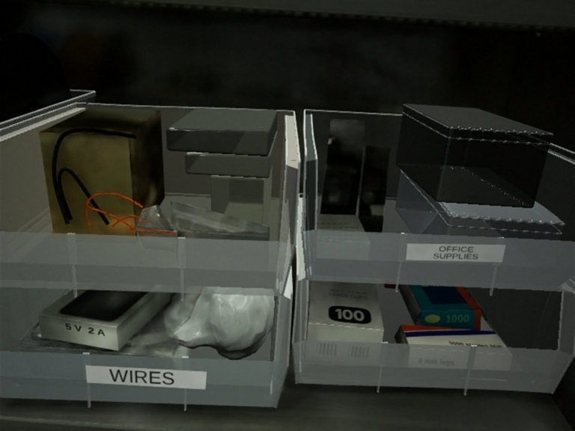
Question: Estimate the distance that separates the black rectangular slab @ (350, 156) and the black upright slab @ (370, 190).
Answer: From the black rectangular slab @ (350, 156) to the black upright slab @ (370, 190) it is 4.6 cm.

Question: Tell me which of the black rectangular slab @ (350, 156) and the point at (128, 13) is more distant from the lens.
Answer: Depth comparison of the black rectangular slab @ (350, 156) and the point at (128, 13): the farther is the point at (128, 13).

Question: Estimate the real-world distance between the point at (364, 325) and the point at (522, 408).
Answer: The point at (364, 325) and the point at (522, 408) are 17.7 cm apart.

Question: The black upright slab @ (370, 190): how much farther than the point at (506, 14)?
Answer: Relative to the camera, the black upright slab @ (370, 190) is deeper than the point at (506, 14) by 26.3 cm.

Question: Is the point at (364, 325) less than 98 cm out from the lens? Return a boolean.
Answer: True

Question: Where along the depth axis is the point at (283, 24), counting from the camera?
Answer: The z-distance from the camera to the point at (283, 24) is 64.4 cm.

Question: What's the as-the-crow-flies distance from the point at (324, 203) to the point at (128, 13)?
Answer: The point at (324, 203) and the point at (128, 13) sit about 37.3 cm from each other.

